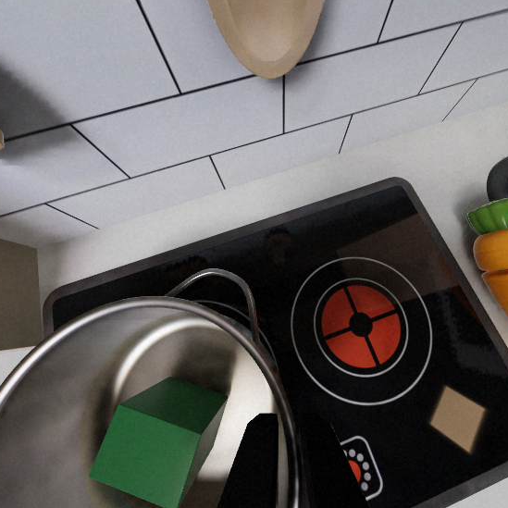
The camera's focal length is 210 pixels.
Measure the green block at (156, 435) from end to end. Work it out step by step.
Real span ~ 4.5 cm
Endpoints: (112, 418), (207, 456)
Span in the image = sqrt((207 - 112)**2 + (456 - 418)**2) = 102 px
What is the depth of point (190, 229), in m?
0.156
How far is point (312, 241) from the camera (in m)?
0.148
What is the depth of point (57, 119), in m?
0.086
